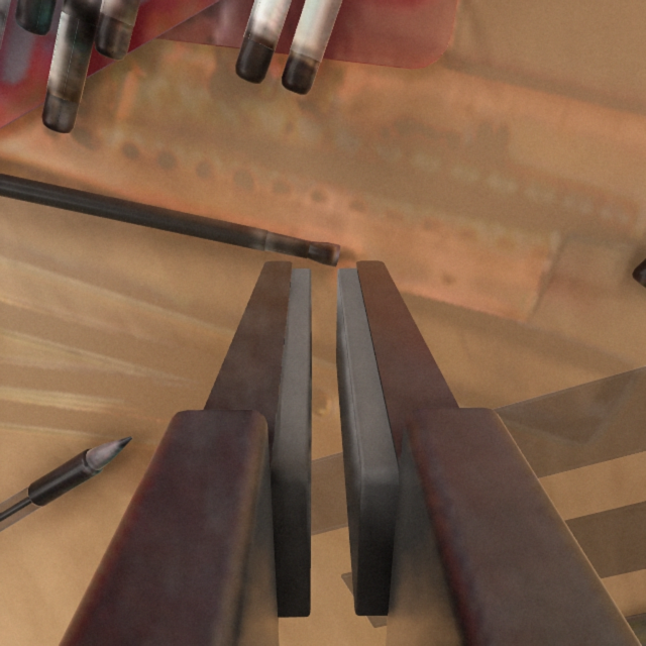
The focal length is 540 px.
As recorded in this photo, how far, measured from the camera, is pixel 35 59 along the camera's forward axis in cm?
12.5

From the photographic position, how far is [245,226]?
13.6cm

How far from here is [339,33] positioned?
0.121 m

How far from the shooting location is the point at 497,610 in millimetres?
25

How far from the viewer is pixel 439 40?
0.121 meters

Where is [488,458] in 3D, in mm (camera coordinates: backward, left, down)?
(-35, -11, 9)

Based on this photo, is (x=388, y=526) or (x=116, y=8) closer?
(x=388, y=526)

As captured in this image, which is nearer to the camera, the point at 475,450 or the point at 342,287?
the point at 475,450

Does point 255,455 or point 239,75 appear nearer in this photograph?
point 255,455

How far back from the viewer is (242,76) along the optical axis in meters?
0.117

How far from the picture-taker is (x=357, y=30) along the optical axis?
12.1 centimetres

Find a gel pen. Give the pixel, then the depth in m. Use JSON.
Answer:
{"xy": [13, 510], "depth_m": 0.170}

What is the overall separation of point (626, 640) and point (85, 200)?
137 millimetres

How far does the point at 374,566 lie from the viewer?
0.154 feet

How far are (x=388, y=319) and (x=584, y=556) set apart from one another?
0.134 ft

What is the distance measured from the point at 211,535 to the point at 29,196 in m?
0.128

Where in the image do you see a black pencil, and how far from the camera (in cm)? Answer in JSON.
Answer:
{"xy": [251, 62], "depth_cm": 11.5}

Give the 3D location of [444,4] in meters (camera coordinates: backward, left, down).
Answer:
(-0.118, -0.027, -0.070)

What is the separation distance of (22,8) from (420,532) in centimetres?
13.2
